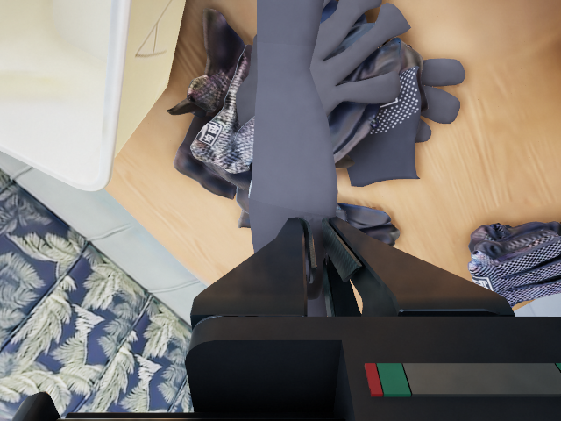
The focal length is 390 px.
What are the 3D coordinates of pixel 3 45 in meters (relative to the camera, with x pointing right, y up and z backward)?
(-0.271, 0.162, -0.379)

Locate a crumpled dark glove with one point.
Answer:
[365,124]

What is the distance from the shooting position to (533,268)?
411mm

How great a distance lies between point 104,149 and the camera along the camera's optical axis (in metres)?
0.31

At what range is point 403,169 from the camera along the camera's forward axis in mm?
413

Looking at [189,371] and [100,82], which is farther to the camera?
[100,82]

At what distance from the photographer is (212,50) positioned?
36.9 centimetres

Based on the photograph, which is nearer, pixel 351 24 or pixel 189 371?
pixel 189 371

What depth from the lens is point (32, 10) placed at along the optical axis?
1.279 ft

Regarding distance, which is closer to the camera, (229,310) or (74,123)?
(229,310)

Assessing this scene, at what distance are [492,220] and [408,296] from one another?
0.43 m

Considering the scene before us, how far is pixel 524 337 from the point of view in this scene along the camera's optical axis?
6.1 centimetres

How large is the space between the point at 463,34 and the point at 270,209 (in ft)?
0.91

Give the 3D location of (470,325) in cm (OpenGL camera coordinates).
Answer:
(3.1, -1.9, -6.3)

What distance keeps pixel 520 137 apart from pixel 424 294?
0.37 m

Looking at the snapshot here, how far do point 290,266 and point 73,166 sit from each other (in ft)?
1.10

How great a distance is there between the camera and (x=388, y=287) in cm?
7.4

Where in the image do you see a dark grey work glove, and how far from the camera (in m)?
(344, 10), 0.306 m

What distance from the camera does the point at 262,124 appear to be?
13.3 cm
